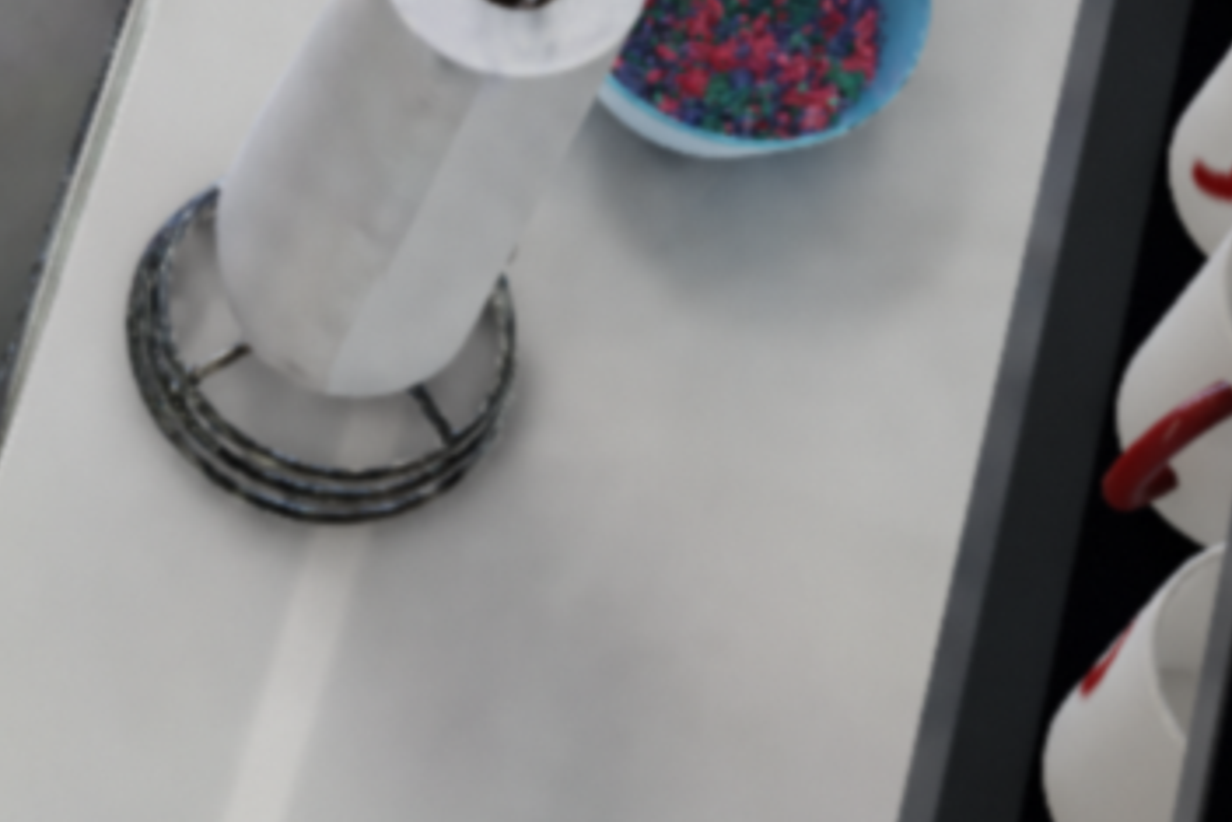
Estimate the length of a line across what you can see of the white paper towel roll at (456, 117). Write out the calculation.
Physical span ≈ 11.5 cm
Opposite edges: (305, 36), (556, 171)
Apparent span = √((556 - 305)² + (171 - 36)²) = 285 px
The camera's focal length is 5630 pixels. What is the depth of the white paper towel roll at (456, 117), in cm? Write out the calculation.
Distance from the camera = focal length × physical span / apparent span = 5630 × 11.5 / 285 = 227.2 cm
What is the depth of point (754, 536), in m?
2.405
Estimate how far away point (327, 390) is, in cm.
234.3
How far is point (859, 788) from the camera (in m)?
2.356
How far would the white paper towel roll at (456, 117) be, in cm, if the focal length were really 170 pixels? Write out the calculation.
Distance from the camera = focal length × physical span / apparent span = 170 × 11.5 / 285 = 6.9 cm
